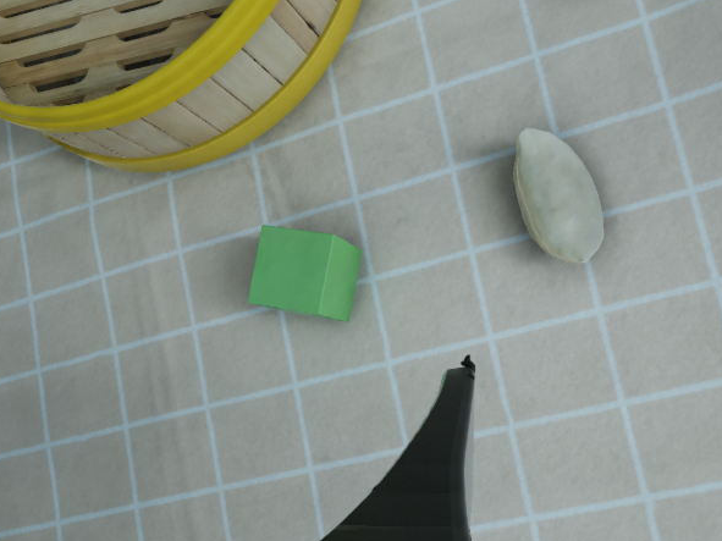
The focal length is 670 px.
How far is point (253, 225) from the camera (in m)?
0.326
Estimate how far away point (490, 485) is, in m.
0.286
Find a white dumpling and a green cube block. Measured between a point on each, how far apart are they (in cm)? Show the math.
White dumpling: at (571, 199), depth ~ 27.3 cm
Green cube block: at (312, 268), depth ~ 28.0 cm
Offset across the image ~ 11.0 cm
Depth offset = 28.0 - 27.3 = 0.7 cm
Distance = sqrt(offset across the image**2 + depth offset**2) = sqrt(11.0**2 + 0.7**2) = 11.0 cm
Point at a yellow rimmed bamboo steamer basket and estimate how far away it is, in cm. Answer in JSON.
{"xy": [196, 103], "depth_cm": 29.1}
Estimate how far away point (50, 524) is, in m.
0.341
